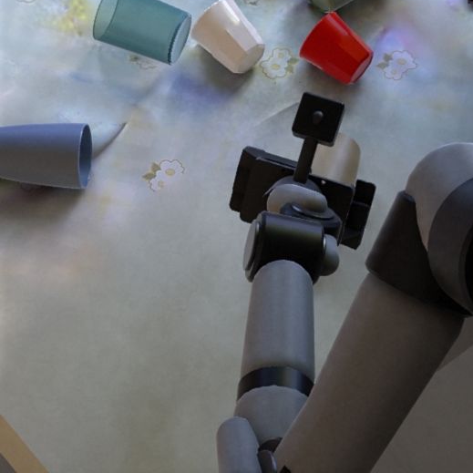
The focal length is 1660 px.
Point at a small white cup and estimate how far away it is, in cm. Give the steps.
Location: (224, 40)
Endpoints: (203, 11), (259, 59)
Span in the image = sqrt((259 - 203)**2 + (59 - 11)**2) = 74 px
Actual span ~ 8.4 cm
Depth = focal length * actual span / span in the image = 1660 * 8.4 / 74 = 188.4 cm
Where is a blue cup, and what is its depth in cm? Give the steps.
Location: (27, 146)
Endpoints: (46, 123), (46, 185)
Span in the image = 185 - 123 = 62 px
Actual span ~ 6.6 cm
Depth = focal length * actual span / span in the image = 1660 * 6.6 / 62 = 176.7 cm
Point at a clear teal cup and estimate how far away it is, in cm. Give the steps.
Location: (138, 20)
Endpoints: (97, 8), (187, 38)
Span in the image = sqrt((187 - 97)**2 + (38 - 8)**2) = 95 px
Actual span ~ 10.9 cm
Depth = focal length * actual span / span in the image = 1660 * 10.9 / 95 = 190.5 cm
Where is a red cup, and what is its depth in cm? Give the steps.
Location: (331, 36)
Endpoints: (320, 68), (355, 33)
Span in the image = sqrt((355 - 320)**2 + (68 - 33)**2) = 49 px
Actual span ~ 5.5 cm
Depth = focal length * actual span / span in the image = 1660 * 5.5 / 49 = 186.3 cm
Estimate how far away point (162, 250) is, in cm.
174.9
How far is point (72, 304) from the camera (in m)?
1.703
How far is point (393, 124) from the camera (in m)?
1.868
